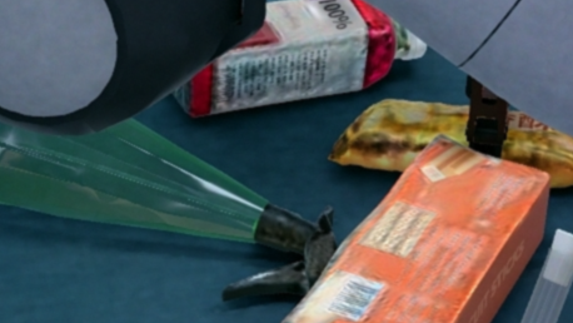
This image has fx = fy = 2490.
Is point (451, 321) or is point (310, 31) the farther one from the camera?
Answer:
point (310, 31)
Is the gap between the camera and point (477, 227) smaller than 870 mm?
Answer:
no
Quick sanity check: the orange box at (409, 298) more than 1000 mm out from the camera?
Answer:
yes
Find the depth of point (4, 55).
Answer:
790 mm
